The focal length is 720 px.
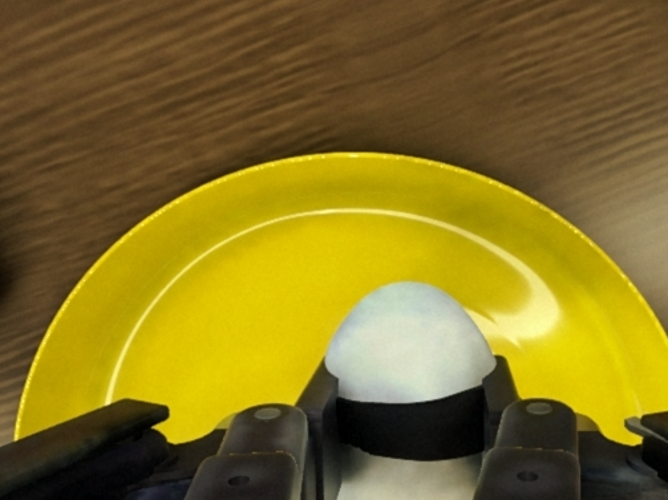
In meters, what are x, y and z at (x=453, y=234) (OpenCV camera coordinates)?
(0.034, -0.004, 0.198)

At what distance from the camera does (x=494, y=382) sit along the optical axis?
13.4 cm

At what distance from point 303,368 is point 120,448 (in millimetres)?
101

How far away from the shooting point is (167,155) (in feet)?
0.690

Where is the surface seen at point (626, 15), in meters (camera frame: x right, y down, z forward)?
(0.079, -0.064, 0.186)

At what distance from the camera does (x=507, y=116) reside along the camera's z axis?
0.639 ft

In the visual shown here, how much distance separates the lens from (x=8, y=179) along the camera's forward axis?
0.714 ft

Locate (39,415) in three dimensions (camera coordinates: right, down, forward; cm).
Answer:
(-7.7, 4.4, 20.8)

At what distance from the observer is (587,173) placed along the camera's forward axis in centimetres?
19.4

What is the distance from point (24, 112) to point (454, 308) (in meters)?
0.138

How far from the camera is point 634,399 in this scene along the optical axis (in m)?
0.197

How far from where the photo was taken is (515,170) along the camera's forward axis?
19.7 centimetres

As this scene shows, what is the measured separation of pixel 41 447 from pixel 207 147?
0.385 feet

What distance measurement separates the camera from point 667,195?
19.2 centimetres

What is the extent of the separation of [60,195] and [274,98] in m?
0.066

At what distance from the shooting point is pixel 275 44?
0.659 ft

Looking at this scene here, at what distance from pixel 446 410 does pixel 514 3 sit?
0.117 metres

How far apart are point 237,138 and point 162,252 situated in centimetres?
3.7
